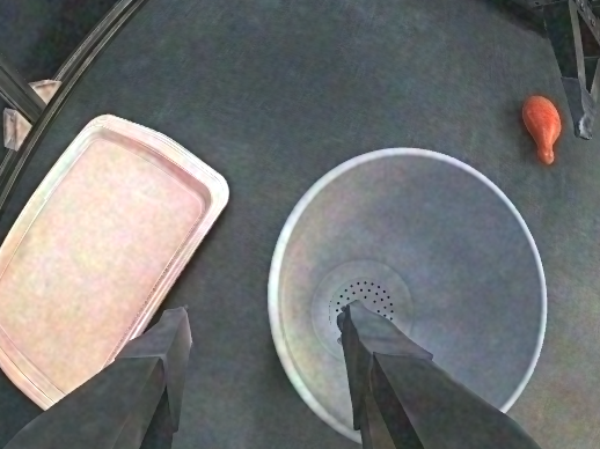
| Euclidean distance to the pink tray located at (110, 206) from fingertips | 196 millimeters |
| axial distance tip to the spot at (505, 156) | 193 millimeters |
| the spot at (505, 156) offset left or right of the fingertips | Right by 210 millimeters |
